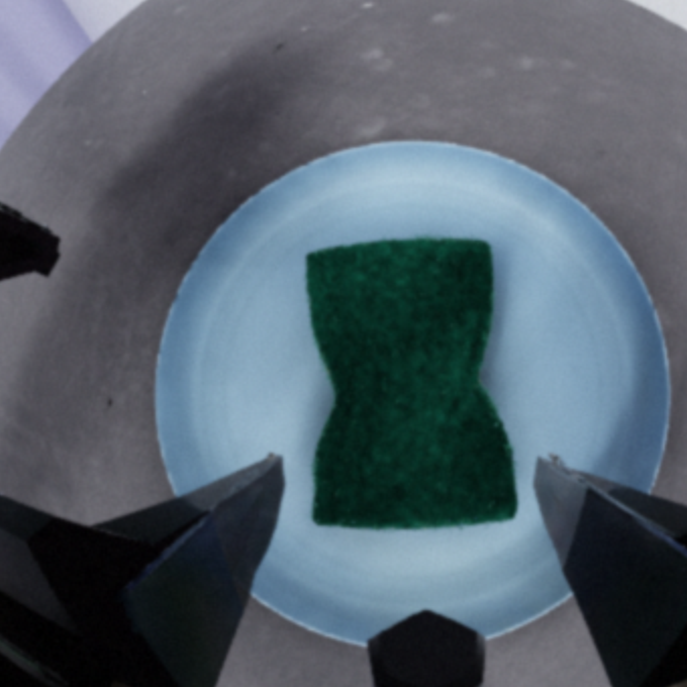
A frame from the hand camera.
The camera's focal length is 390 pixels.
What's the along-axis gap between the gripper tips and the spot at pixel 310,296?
33 millimetres
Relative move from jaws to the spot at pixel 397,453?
Left 4 millimetres / up 3 millimetres / forward 10 millimetres
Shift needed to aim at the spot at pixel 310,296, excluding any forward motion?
Left 33 millimetres / up 49 millimetres
